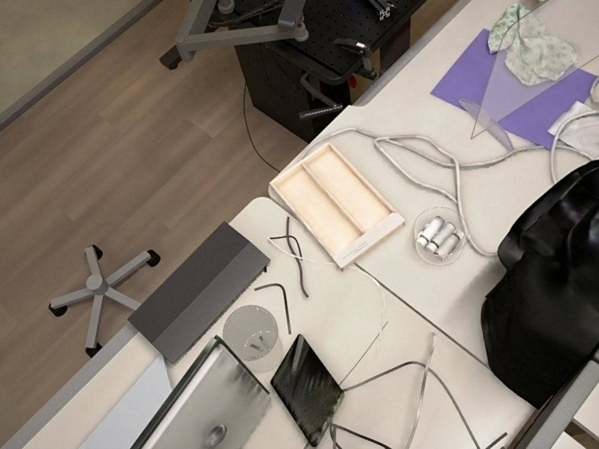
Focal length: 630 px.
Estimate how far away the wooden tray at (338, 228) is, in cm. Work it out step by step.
Actual span ≈ 18.4 cm
Edges: (306, 229), (366, 179)
Span in pixels = √((366 − 306)² + (229 − 179)²) = 78 px
Distance from the camera = focal length × actual span ÷ span in pixels = 630 × 18.4 ÷ 78 = 148.6 cm
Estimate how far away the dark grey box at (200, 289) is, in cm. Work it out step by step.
Actual span ≈ 30.2 cm
Edges: (150, 341), (249, 240)
Span in pixels = √((249 − 150)² + (341 − 240)²) = 141 px
Distance from the camera = focal length × actual span ÷ span in pixels = 630 × 30.2 ÷ 141 = 134.9 cm
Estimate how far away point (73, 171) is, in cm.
255.2
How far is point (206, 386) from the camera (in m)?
0.90
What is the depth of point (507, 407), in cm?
121.3
